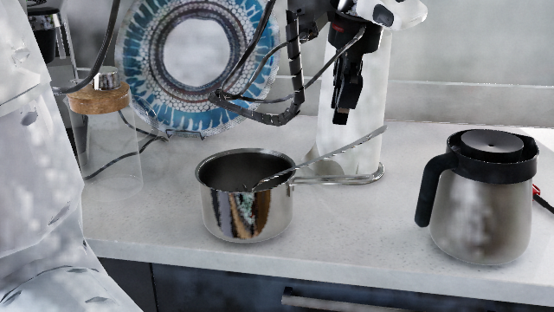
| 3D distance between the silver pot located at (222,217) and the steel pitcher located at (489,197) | 16.1 inches |
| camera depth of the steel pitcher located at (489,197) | 31.1 inches |
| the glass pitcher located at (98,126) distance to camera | 38.5 inches |
